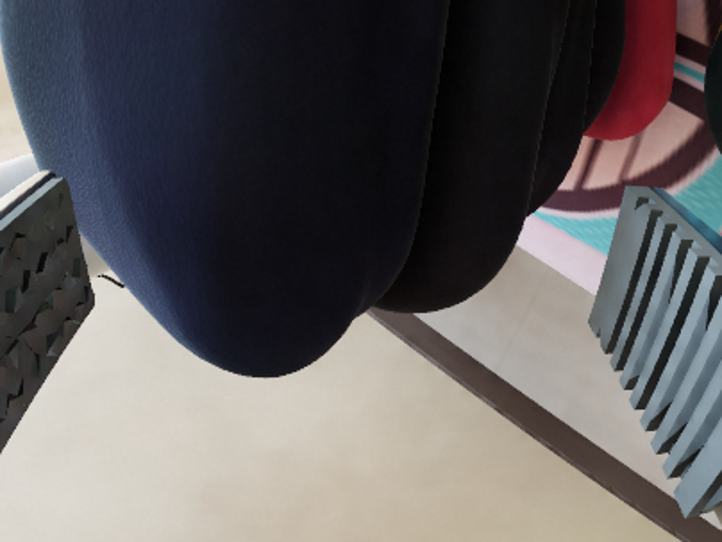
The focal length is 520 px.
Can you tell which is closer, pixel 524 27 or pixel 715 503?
pixel 715 503

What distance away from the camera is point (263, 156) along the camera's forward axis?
66 mm

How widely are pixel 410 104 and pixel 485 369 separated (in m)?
1.00

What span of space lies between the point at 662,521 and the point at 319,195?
1014mm

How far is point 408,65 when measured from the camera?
0.07 meters

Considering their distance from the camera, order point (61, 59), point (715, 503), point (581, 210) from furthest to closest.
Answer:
1. point (581, 210)
2. point (61, 59)
3. point (715, 503)

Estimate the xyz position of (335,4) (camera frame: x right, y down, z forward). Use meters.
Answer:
(-0.003, -0.034, 0.060)

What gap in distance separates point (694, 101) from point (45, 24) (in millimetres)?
223

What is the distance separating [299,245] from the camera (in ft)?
0.24

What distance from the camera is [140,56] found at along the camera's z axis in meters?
0.07

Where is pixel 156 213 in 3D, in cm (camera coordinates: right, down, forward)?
(-3.3, -0.9, 7.8)

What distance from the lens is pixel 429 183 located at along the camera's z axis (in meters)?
0.09

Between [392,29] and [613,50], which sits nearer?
[392,29]

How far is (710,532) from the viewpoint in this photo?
0.75 m

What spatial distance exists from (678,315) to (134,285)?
9.6 centimetres

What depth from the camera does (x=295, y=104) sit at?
64 millimetres

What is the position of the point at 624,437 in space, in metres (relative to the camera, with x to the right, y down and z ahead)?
(0.485, 0.316, 0.852)

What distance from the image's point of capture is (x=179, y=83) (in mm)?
65

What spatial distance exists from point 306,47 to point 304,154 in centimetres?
1.4

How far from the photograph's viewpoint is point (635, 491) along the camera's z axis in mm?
824

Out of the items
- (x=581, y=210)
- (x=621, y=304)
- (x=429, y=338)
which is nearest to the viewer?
(x=621, y=304)

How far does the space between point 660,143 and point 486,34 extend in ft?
0.51

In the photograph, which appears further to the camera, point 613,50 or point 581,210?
point 581,210
